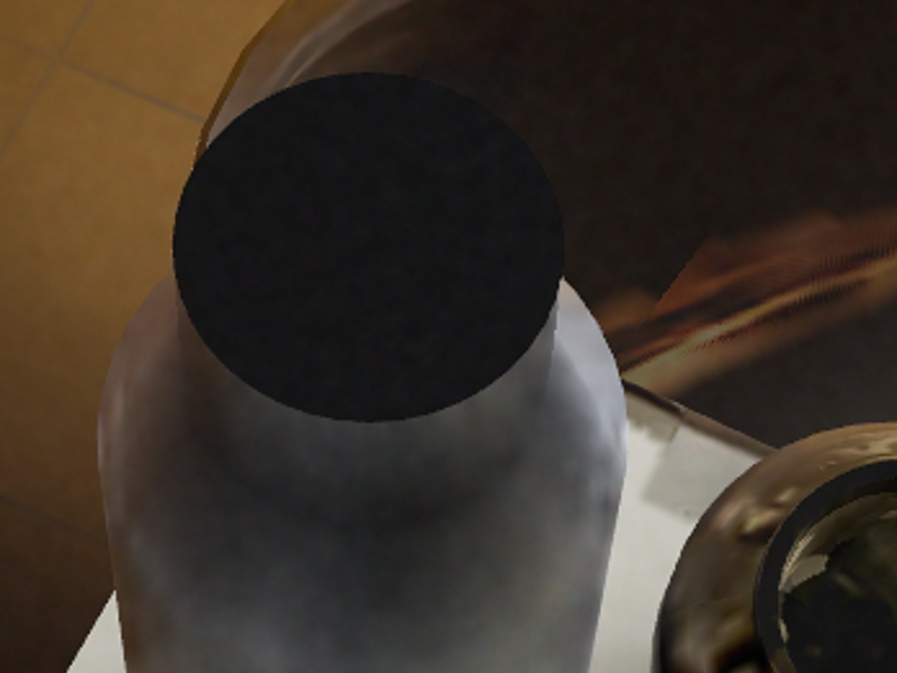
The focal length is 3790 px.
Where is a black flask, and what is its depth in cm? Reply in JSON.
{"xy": [408, 357], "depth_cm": 56.5}
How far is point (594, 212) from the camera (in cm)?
151.6
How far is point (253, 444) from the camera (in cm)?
58.0
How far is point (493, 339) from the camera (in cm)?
56.8
